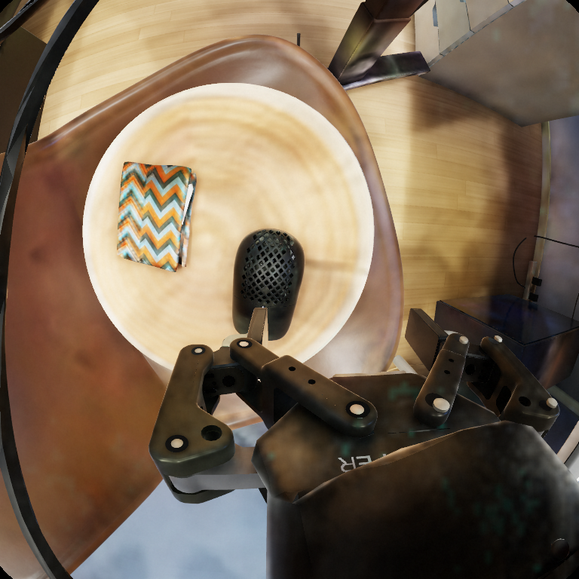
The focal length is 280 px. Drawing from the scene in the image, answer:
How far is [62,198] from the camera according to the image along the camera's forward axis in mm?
257

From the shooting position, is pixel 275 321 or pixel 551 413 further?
pixel 275 321

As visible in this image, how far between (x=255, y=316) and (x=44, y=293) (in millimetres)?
307

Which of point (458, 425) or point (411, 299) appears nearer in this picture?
point (458, 425)

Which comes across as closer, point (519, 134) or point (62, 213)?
point (62, 213)

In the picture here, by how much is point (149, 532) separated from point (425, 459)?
0.772 m

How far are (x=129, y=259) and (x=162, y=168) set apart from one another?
10.1cm

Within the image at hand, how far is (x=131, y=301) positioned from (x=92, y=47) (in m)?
1.041

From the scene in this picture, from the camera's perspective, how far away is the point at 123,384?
0.325 metres

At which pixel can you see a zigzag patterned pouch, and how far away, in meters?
(167,205), 0.233 meters

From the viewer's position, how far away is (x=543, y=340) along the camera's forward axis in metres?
0.503

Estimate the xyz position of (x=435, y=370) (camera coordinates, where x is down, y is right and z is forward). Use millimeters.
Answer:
(29, 51, 85)

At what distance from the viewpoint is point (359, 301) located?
0.377m

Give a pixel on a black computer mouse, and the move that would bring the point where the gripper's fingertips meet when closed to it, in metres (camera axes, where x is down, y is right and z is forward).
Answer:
(264, 253), offset (-0.047, -0.052, 0.072)

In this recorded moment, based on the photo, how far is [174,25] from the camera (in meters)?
0.554

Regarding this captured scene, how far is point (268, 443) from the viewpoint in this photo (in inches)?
2.60

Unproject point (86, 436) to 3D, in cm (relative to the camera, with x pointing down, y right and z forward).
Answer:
(17.8, -24.5, 23.6)

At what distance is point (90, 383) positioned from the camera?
28.1 centimetres

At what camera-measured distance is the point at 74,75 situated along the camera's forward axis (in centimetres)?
54.6
